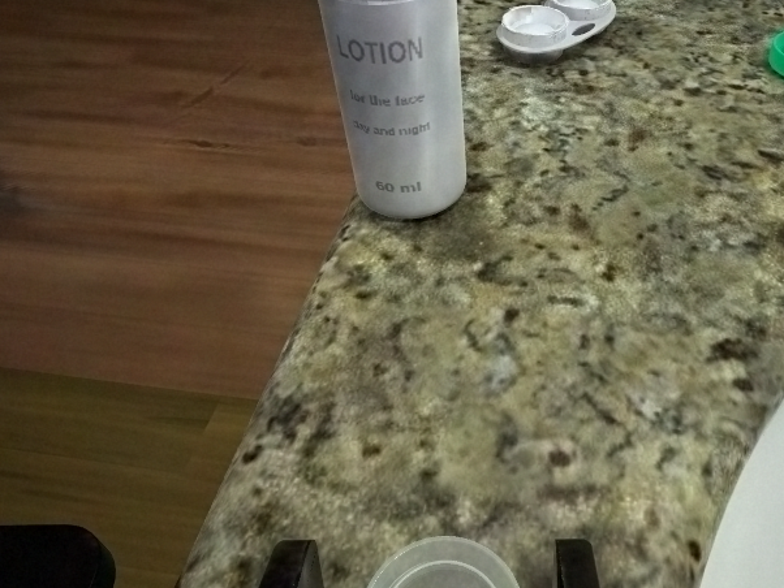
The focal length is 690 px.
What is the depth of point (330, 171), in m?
1.656
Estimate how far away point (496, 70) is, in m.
0.285
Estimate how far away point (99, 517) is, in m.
1.038
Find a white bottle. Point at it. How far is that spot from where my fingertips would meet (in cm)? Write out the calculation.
Where the fingertips would meet: pixel (436, 567), depth ≈ 13.5 cm
White bottle: pixel (400, 76), depth ≈ 18.1 cm
Forward = object depth − fingertip depth = 18.1 − 13.5 = 4.6 cm
Right of the fingertips ≈ -1.3 cm
Down from the fingertips ≈ -11.1 cm
Straight-line distance = √(forward² + right² + down²) = √(4.6² + (-1.3)² + (-11.1)²) = 12.1 cm
